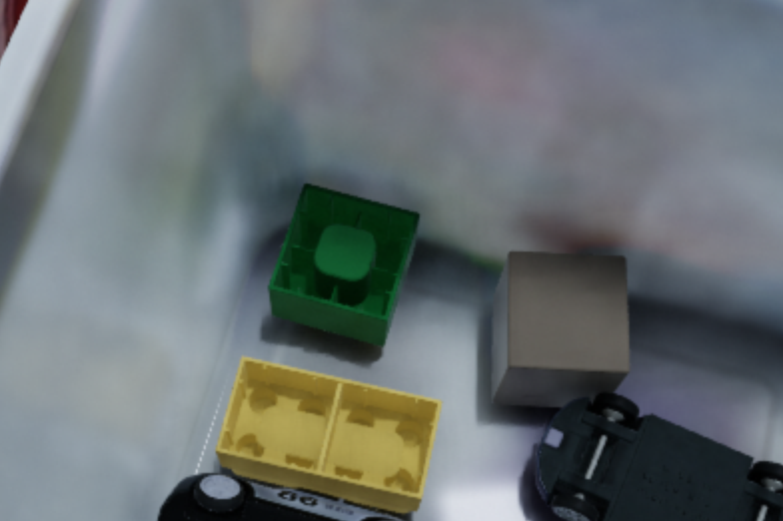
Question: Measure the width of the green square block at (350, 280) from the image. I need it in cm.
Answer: 3.0 cm

